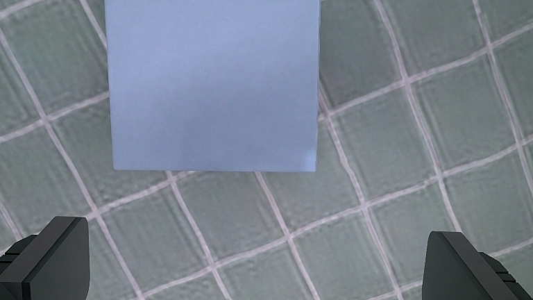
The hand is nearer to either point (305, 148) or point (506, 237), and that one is point (305, 148).
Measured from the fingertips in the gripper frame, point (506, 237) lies 12 centimeters right, 5 centimeters down and 12 centimeters forward.
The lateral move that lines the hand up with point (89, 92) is 8 centimeters left.
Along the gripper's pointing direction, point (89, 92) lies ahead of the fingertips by 11 centimeters.
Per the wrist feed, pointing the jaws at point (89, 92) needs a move up.
